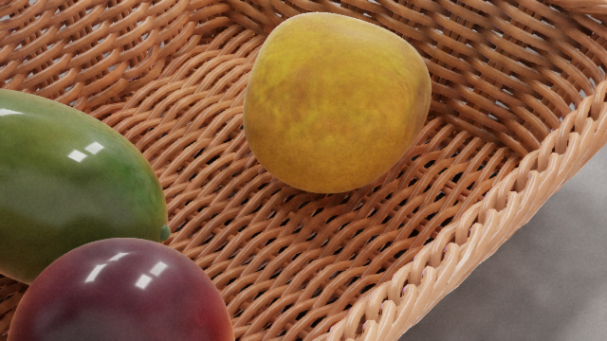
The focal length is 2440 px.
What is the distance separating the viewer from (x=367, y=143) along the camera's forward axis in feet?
2.433

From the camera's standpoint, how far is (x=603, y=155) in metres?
0.823

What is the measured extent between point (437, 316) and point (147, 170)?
0.104 m

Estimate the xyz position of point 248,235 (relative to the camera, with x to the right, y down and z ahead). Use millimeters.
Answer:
(-17, 20, 756)

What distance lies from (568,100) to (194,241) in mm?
132

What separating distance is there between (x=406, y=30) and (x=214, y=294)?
0.191m

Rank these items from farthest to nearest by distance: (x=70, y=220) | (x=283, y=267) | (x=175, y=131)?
(x=175, y=131), (x=283, y=267), (x=70, y=220)

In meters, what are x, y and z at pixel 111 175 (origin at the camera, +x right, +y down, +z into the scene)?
(-0.055, 0.002, 0.701)

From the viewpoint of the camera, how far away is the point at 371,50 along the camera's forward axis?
2.471 feet

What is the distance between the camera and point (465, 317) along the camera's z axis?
2.465ft

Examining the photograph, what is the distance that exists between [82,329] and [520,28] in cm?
22.5

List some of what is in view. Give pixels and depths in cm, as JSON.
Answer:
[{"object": "golden yellow fruit", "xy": [360, 117], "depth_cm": 73.9}]

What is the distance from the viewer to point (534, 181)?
27.66 inches

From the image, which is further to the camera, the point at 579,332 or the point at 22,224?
the point at 579,332

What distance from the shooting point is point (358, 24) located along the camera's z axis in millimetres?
778

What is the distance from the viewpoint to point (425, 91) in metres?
0.767

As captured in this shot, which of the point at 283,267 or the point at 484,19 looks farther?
the point at 484,19

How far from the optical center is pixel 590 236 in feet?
2.583
